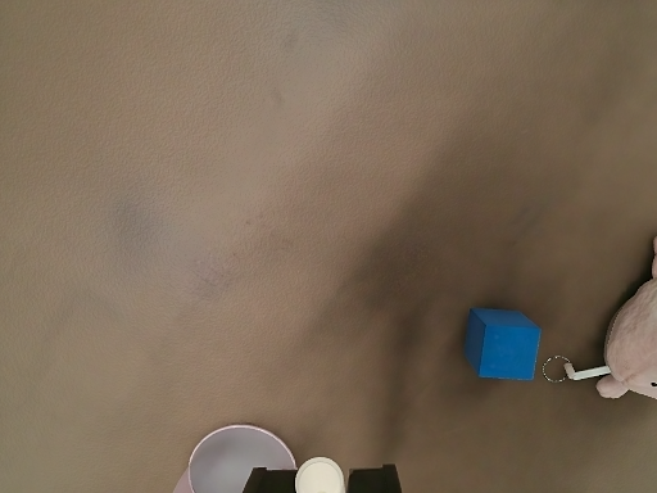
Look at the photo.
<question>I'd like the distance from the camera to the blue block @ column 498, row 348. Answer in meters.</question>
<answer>Roughly 0.295 meters from the viewpoint.</answer>
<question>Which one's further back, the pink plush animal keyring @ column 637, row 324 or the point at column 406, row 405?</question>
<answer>The point at column 406, row 405.</answer>
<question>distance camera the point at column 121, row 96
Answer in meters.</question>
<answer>Approximately 0.302 meters.</answer>
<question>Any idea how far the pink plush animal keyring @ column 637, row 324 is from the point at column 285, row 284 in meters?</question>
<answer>roughly 0.222 meters</answer>
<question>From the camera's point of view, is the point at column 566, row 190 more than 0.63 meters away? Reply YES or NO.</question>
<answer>NO</answer>
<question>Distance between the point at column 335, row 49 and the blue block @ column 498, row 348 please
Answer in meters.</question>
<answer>They're about 0.212 meters apart.</answer>
